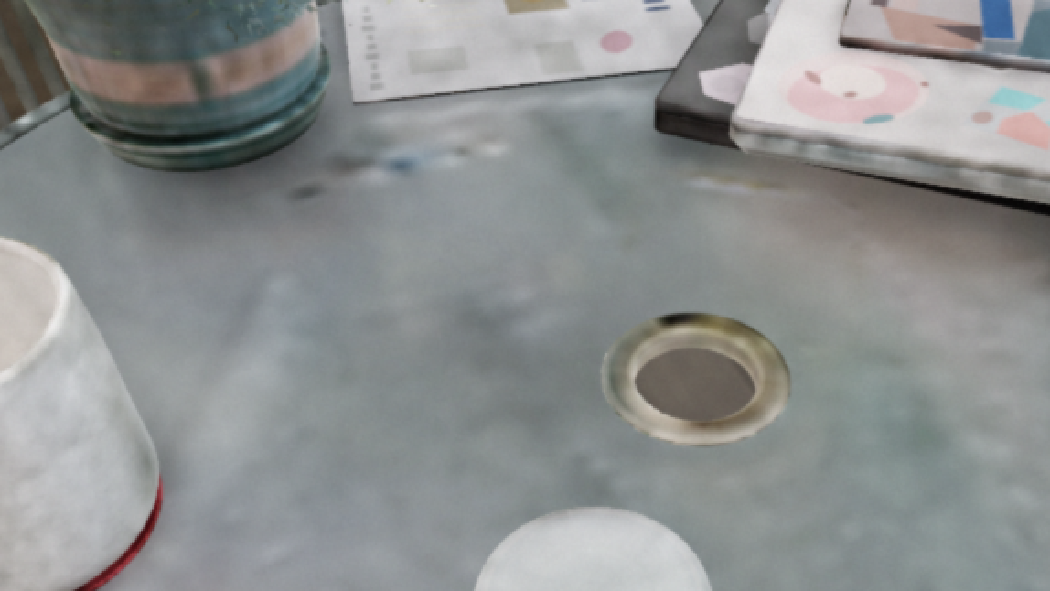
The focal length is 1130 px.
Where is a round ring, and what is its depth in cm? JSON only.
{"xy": [621, 357], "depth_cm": 46.3}
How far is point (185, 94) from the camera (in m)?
0.52
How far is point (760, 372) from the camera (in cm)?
45.9
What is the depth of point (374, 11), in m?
0.67
